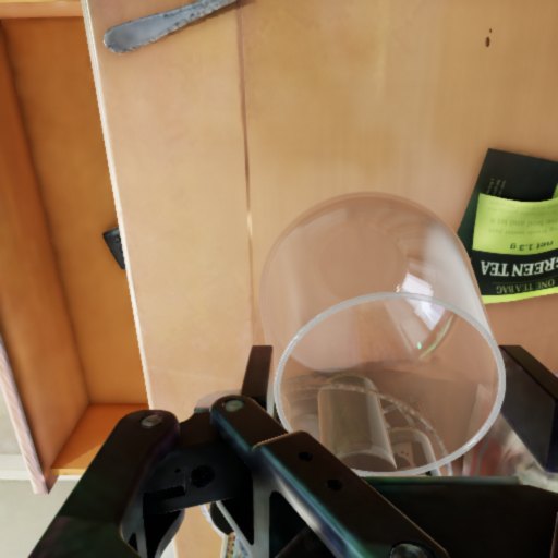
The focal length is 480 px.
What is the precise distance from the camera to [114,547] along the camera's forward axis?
0.244ft

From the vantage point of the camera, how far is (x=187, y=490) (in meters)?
0.110

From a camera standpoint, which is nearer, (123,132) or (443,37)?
(443,37)

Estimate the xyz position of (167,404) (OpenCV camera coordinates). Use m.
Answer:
(-0.086, 0.097, 0.366)

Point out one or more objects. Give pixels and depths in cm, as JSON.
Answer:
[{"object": "clear drinking glass", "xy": [400, 324], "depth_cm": 24.0}, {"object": "silver fork", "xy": [145, 35], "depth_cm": 25.8}]

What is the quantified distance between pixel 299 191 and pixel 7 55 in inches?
15.54

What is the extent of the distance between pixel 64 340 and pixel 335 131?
18.96 inches

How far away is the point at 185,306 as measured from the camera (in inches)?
12.98

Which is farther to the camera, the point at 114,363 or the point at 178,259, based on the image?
the point at 114,363

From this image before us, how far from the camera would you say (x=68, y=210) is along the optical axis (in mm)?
562

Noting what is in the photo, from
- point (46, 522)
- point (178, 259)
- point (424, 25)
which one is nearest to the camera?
point (424, 25)

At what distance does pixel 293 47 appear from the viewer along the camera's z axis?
0.260 meters

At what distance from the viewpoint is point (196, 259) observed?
1.033 ft

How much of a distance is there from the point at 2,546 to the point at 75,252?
3.848 ft

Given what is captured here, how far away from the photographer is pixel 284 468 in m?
0.085

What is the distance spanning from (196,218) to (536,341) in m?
0.248

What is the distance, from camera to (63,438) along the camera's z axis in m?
0.607

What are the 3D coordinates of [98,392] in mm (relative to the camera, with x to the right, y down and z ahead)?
(-254, 161, 672)
